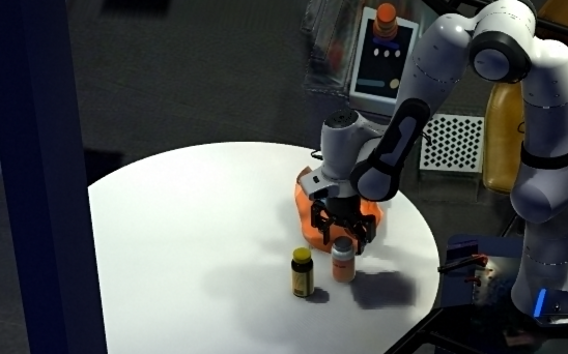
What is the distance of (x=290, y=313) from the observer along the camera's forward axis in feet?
12.85

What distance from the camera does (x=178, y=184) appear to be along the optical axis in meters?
4.28

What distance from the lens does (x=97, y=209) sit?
165.82 inches

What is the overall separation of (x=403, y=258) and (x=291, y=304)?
0.944 feet

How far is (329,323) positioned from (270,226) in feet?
1.16

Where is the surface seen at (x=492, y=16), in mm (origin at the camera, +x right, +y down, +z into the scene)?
(398, -307, 3491)

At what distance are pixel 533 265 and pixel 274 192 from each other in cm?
73.3

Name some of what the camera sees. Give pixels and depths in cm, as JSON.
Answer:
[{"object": "bottle", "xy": [342, 264], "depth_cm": 395.2}]

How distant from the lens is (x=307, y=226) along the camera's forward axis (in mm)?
4074

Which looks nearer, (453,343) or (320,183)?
(453,343)

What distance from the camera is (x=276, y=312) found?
12.862 feet

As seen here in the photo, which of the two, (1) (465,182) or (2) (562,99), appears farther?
(1) (465,182)

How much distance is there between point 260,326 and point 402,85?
639 millimetres

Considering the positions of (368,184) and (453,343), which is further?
(368,184)

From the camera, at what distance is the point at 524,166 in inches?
141.57

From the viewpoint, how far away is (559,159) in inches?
140.24

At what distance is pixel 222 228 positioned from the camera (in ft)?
13.61

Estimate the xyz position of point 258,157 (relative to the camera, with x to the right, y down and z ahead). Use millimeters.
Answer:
(-60, -46, 4349)
